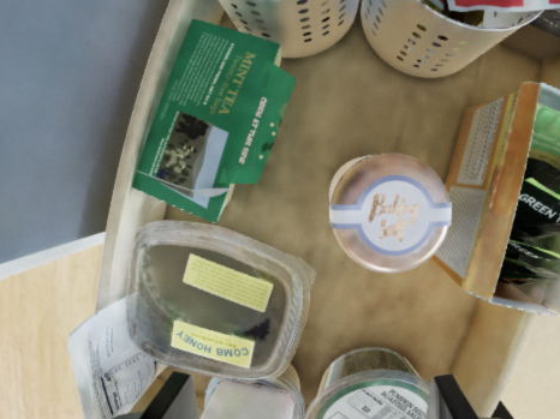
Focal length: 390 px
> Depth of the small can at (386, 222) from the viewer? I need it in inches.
7.8 in
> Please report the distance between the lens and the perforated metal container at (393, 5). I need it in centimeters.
22.7 cm
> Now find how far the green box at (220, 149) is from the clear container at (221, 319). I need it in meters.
0.131 m
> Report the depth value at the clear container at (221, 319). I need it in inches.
11.0 in
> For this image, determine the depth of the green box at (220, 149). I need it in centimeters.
24.9 cm
